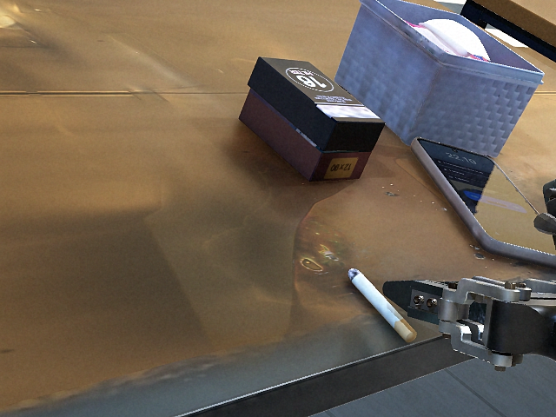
- camera to the cigarette pack at (351,127) distance pls
(in millimeters) Return JSON.
- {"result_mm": 792}
- How far away does the point at (426,356) sit from the point where this was shot? (in millimeters) Return JSON.
- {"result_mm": 664}
- Which has the larger distance to the camera, the point at (86,403) or the black smartphone at (476,195)? Return JSON.
- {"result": "black smartphone at (476,195)"}
- What's the depth of the white cigarette at (392,314) in this frame? (in millimeters) Return JSON.
- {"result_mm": 647}
- Which one's nearer, the point at (478,164) or the point at (127,292)? Return JSON.
- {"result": "point at (127,292)"}
- Please estimate how far the black smartphone at (476,195) lies from the cigarette pack at (351,127). (in millimeters) Return JSON.
- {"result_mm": 136}
- Which of the two, the point at (255,166) or the point at (507,77), is further from the camera? Return JSON.
- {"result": "point at (507,77)"}
- Length of the straight line joining the white cigarette at (392,314) and the point at (507,77)? (in millimeters) Return JSON.
- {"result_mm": 378}
